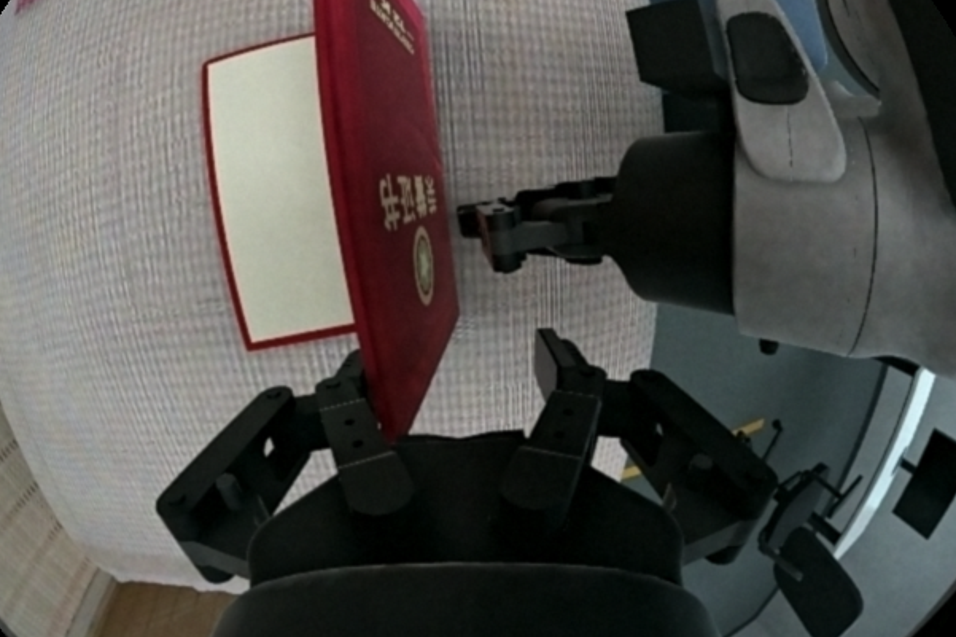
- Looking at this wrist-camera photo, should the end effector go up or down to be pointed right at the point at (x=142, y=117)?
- up
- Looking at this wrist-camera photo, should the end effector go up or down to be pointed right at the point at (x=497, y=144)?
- up
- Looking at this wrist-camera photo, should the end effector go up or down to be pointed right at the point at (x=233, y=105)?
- up
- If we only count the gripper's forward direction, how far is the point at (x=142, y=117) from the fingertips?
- 3.6in
